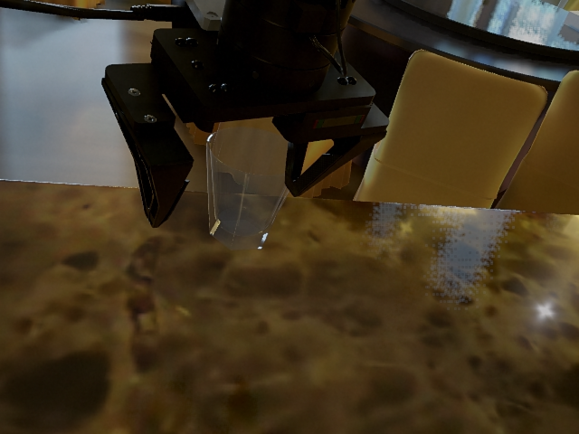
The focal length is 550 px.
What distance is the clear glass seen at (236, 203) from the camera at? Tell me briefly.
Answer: 0.431 m.
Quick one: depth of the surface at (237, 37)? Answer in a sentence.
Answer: It's 0.245 m away.
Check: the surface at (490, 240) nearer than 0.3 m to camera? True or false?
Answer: False
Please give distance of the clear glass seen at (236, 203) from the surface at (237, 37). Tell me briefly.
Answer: Best guess: 0.200 m.
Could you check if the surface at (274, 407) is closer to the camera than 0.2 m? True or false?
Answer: False
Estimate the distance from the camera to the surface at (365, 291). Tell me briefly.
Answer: Estimated at 0.465 m.
